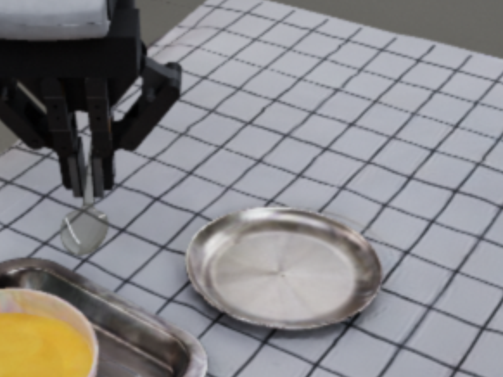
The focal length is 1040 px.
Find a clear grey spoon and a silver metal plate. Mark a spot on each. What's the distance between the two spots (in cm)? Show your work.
Clear grey spoon: pixel (83, 225), depth ≈ 68.0 cm
Silver metal plate: pixel (275, 260), depth ≈ 75.8 cm
Gap in the image plane ≈ 13.8 cm
Depth gap = 75.8 - 68.0 = 7.8 cm
Total distance = √(gap in the image plane² + depth gap²) = √(13.8² + 7.8²) = 15.9 cm
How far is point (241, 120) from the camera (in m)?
0.919
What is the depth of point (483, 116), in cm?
91.3
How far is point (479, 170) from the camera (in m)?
0.846
